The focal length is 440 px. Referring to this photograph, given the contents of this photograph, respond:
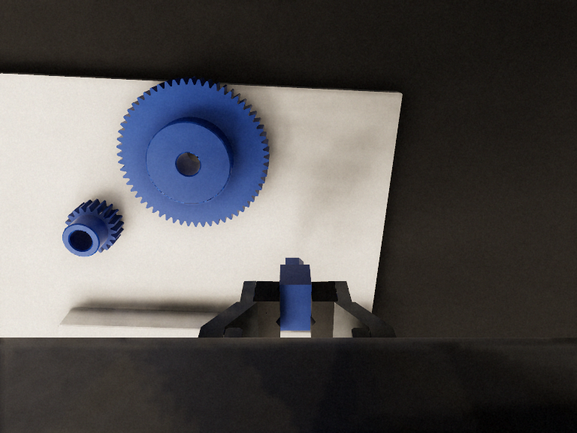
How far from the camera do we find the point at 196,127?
16.7 centimetres

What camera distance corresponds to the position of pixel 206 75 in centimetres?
18.5

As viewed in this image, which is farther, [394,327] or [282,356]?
[394,327]

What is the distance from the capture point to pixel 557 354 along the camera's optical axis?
0.387ft

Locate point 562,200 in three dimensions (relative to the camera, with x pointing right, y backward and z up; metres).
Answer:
(0.130, -0.209, 0.008)

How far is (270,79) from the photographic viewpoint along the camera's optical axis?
7.34 inches

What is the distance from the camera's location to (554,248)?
0.218 meters

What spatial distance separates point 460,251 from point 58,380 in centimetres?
18.1

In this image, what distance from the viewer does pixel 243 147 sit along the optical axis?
0.181 metres

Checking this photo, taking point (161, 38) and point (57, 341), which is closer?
point (57, 341)

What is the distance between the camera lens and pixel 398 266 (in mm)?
221

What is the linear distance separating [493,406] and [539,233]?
140mm

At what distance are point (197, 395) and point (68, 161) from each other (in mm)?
132

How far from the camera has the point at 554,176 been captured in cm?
20.4

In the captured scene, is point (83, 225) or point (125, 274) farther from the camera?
point (125, 274)

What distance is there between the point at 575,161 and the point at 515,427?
151 millimetres

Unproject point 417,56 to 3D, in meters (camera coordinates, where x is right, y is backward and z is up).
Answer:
(0.054, -0.184, 0.067)
